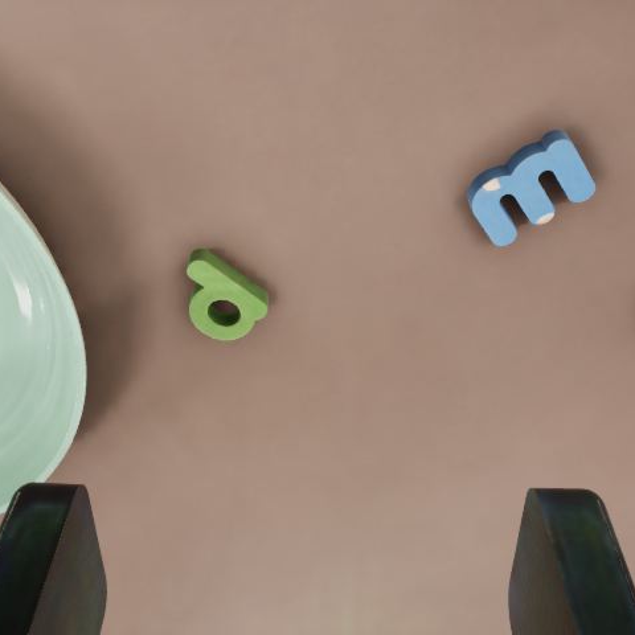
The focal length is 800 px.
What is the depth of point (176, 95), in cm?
24.3
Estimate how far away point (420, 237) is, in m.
0.27
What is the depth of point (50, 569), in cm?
7.7
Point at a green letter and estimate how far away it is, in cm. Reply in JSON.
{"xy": [211, 274], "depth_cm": 27.0}
